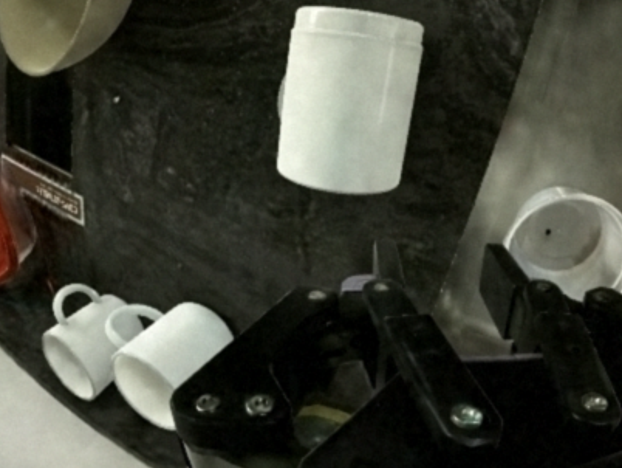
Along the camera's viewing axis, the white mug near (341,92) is 0.191 m out.
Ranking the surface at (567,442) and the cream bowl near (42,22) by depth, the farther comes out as the cream bowl near (42,22).
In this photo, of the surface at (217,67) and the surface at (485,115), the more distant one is the surface at (217,67).
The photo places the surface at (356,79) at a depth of 0.188 m.
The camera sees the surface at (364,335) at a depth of 0.121 m.
